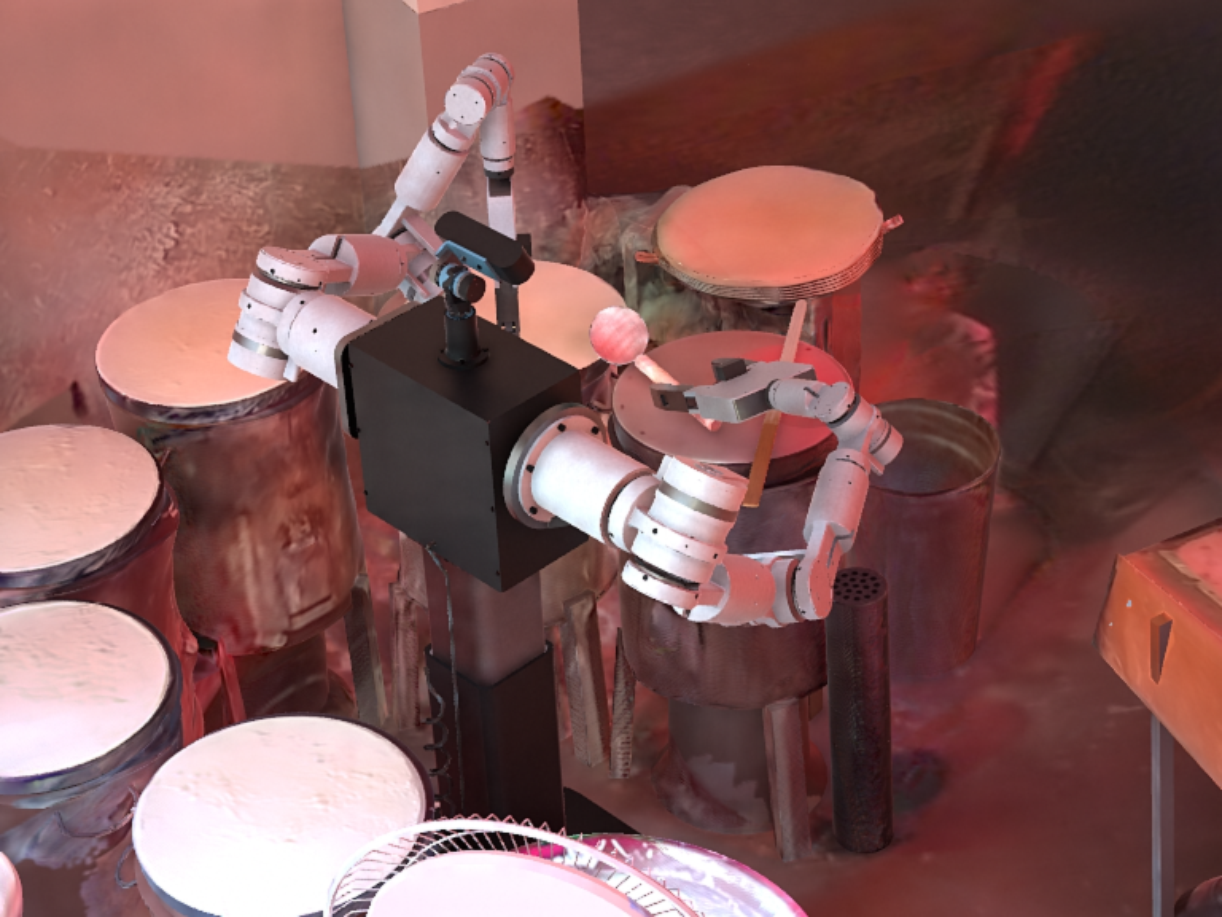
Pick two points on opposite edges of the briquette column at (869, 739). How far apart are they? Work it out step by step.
Real span ≈ 10.2 cm
Edges: (829, 741), (891, 739)
Span in pixels = √((891 − 829)² + (741 − 739)²) = 62 px
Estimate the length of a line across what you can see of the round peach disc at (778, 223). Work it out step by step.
Real span ≈ 38.3 cm
Edges: (660, 223), (876, 223)
Span in pixels = 876 − 660 = 216 px
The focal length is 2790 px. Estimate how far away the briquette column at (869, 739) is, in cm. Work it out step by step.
Depth = focal length × real span ÷ span in pixels = 2790 × 10.2 ÷ 62 = 459.0 cm
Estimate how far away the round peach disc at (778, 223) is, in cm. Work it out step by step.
Depth = focal length × real span ÷ span in pixels = 2790 × 38.3 ÷ 216 = 494.7 cm
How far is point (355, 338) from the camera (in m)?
3.81
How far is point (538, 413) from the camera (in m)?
3.67
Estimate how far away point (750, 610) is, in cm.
370.6
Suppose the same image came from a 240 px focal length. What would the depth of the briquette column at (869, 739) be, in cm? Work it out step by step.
Depth = focal length × real span ÷ span in pixels = 240 × 10.2 ÷ 62 = 39.5 cm
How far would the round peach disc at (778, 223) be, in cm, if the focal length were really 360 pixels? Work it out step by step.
Depth = focal length × real span ÷ span in pixels = 360 × 38.3 ÷ 216 = 63.8 cm
